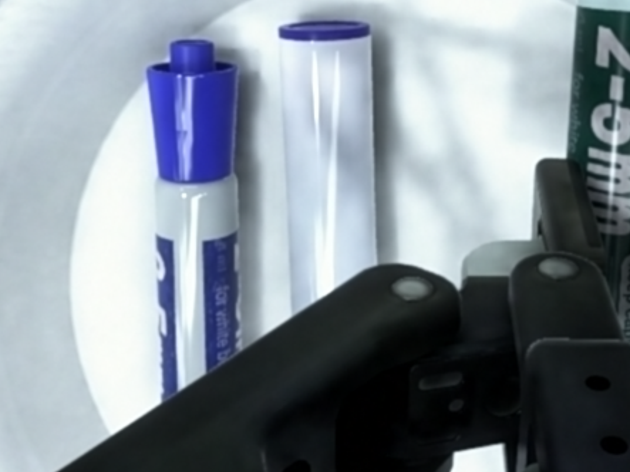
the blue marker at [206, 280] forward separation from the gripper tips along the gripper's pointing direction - 1 inch
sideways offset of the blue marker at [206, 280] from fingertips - 3 inches left
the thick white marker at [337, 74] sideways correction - 2 inches left
